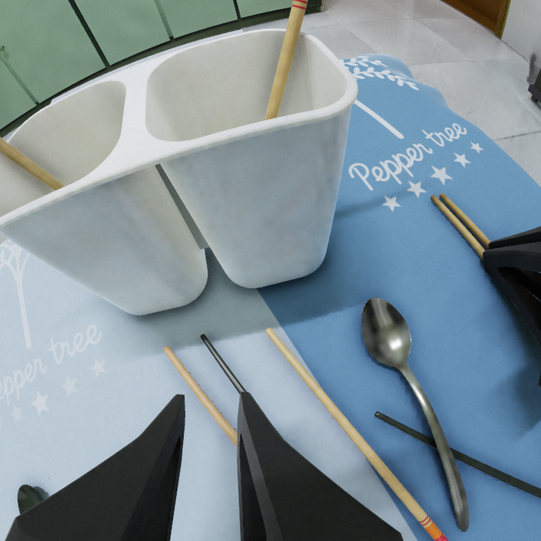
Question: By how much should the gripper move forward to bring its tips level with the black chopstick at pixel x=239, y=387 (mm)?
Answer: 50 mm.

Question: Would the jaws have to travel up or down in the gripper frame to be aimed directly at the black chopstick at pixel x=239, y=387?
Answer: Down.

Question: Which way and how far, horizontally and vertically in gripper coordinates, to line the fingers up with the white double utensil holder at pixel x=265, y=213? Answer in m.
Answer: 0.020 m right; 0.060 m up.

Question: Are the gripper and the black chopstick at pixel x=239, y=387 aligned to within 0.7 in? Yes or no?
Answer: No.

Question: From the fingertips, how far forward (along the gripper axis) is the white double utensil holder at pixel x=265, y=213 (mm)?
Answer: 41 mm.

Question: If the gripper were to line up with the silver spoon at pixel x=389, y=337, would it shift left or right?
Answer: Right.

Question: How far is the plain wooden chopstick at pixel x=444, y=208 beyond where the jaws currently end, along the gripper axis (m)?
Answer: 0.102 m.

